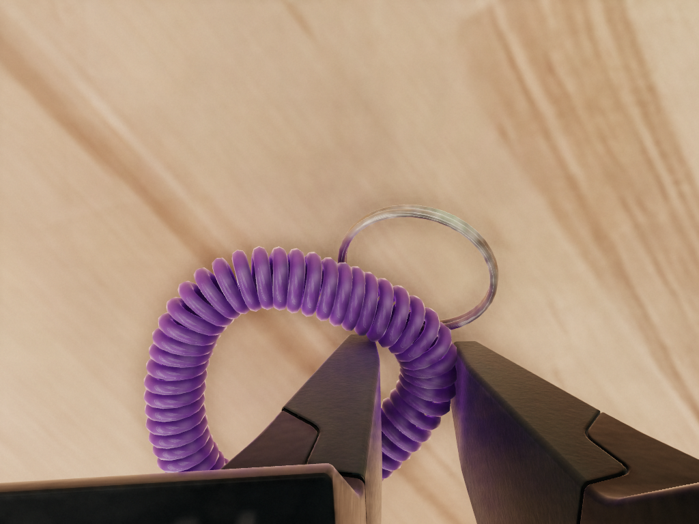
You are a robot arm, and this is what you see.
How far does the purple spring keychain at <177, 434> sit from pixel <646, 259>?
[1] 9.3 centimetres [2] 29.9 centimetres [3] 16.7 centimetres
1
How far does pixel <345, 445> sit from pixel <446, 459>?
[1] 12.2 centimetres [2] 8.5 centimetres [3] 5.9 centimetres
2
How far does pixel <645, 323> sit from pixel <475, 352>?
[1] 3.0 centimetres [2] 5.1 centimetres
2
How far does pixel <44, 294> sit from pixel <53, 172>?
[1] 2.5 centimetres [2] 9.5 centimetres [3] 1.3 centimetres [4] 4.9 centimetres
1
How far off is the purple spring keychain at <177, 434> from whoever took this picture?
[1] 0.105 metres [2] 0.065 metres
1
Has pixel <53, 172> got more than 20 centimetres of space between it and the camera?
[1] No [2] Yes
1
